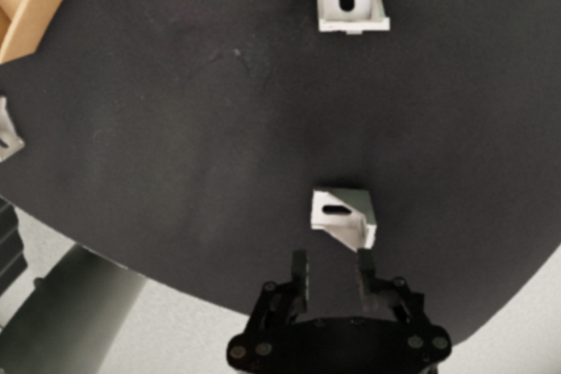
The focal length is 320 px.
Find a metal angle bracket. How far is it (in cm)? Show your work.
Location: (360, 225)
Edges: (342, 242), (346, 188)
Apparent size = sqrt((346 - 342)^2 + (242 - 188)^2) = 54 px
True size: about 3.9 cm
Distance = focal length * true size / apparent size = 320 * 3.9 / 54 = 23.1 cm
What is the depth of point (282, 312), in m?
0.133
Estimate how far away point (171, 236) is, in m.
0.258
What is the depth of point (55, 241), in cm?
126.7
